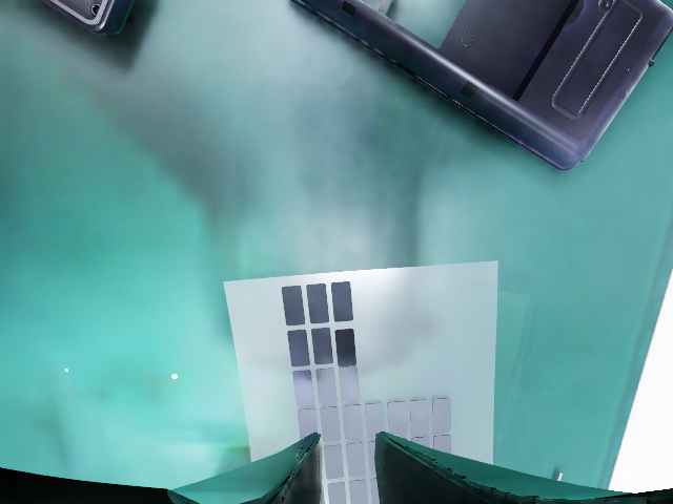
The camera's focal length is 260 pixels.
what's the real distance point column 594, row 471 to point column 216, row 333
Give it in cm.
Close to 20.2 cm.
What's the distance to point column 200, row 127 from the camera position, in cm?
Depth: 9.8 cm.
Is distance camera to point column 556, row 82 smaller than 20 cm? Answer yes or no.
yes
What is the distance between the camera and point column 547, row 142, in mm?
It's 92 mm away.
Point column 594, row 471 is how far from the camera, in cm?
13.2 cm, roughly.
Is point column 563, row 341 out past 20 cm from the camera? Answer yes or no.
no
